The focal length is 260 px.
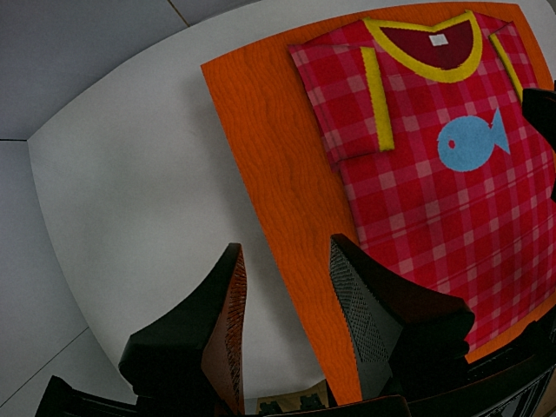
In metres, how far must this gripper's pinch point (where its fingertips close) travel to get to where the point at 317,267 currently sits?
0.129

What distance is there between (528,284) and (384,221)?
0.864 feet

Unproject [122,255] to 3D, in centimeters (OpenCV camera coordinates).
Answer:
(-24.5, 7.5, 35.2)

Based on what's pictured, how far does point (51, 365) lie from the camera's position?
0.844 feet

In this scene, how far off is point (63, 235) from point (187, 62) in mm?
372

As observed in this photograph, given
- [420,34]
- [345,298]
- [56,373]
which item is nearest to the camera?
[345,298]

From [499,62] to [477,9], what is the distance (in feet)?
0.248

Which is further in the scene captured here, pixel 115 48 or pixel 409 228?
pixel 115 48

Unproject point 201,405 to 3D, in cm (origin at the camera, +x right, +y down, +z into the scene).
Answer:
(-1.9, 5.0, 5.0)

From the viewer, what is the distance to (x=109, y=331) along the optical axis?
381mm

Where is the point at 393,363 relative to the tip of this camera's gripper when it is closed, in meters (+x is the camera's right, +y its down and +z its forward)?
(0.026, 0.020, -0.064)

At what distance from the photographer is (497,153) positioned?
205 millimetres

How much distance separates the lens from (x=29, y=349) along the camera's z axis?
0.228 m

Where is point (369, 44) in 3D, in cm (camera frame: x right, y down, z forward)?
(8.7, -15.5, 19.9)

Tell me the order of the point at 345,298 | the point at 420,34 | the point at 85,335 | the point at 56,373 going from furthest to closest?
the point at 85,335, the point at 56,373, the point at 420,34, the point at 345,298

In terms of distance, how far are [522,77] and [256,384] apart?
0.603 meters

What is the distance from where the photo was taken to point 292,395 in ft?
4.093

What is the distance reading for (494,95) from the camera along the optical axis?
19.4cm

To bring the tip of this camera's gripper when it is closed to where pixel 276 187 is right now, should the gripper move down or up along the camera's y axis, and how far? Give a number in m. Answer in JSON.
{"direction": "up", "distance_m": 0.040}

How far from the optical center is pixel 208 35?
0.969 ft

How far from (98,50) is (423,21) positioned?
16.02 inches

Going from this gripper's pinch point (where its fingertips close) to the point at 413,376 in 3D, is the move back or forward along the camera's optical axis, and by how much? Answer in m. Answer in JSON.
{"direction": "back", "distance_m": 0.067}

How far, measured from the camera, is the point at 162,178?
329 mm

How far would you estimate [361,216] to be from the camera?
22.4 centimetres

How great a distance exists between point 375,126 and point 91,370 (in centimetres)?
60.4

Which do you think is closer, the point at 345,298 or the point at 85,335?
the point at 345,298
